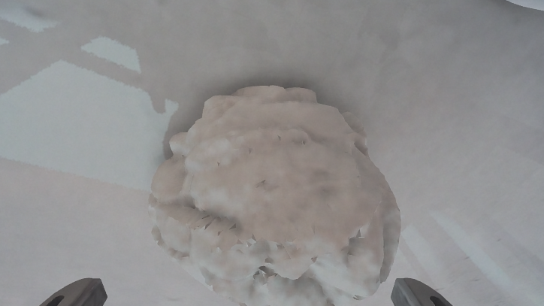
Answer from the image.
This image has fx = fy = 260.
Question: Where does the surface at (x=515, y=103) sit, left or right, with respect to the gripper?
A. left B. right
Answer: B.

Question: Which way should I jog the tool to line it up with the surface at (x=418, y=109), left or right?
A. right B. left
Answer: A.

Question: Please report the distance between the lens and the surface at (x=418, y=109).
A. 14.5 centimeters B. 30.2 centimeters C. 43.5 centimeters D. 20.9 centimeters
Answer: A.

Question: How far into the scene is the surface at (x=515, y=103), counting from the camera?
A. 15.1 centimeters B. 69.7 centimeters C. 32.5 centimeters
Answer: A.

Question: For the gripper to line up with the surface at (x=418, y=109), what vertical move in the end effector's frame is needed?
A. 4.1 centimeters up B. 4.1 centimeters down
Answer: A.

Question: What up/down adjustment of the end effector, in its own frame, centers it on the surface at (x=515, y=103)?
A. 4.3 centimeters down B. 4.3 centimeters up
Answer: B.

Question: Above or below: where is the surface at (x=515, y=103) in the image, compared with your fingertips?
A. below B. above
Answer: B.

